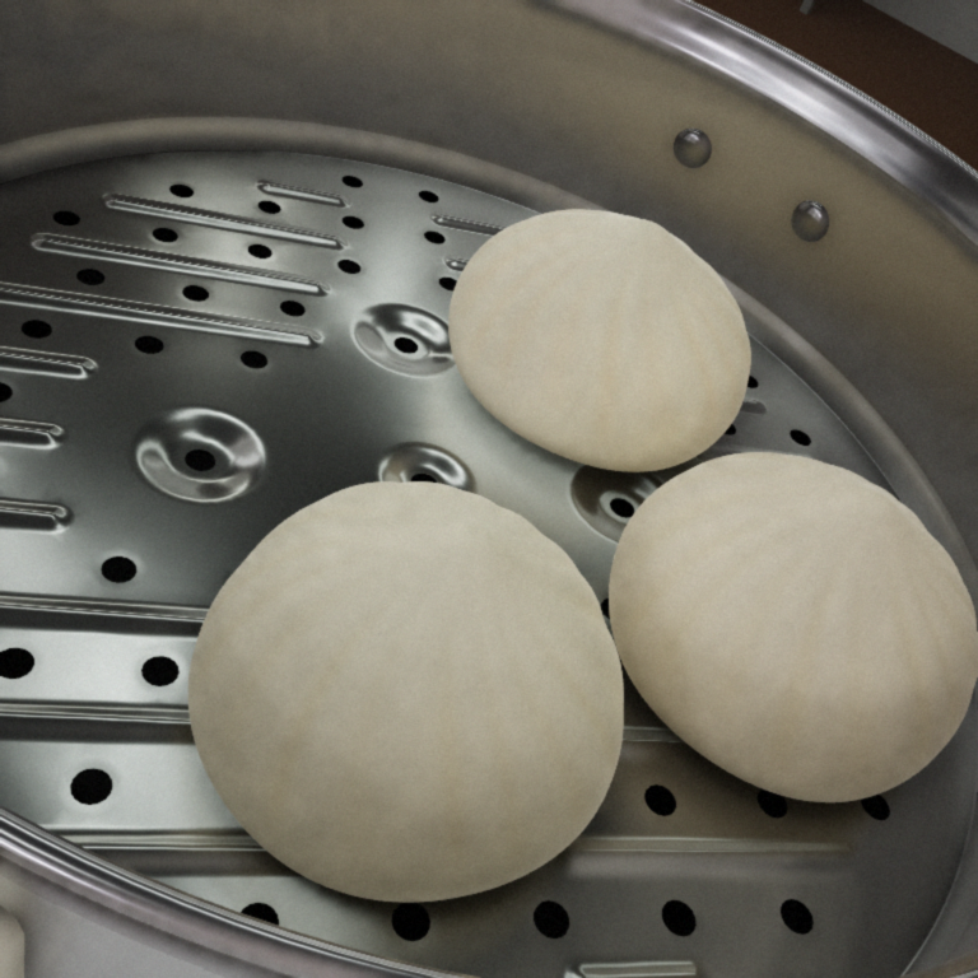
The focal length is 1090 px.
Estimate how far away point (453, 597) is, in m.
0.17
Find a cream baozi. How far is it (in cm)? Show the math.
Pixel: (819, 650)
Endpoints: (659, 487), (931, 760)
Span in pixels = √((931 - 659)² + (760 - 487)²) = 385 px
True span ≈ 7.7 cm
Distance from the camera = focal length × true span / span in pixels = 1090 × 7.7 / 385 = 21.8 cm
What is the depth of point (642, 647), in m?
0.22
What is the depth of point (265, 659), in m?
0.17
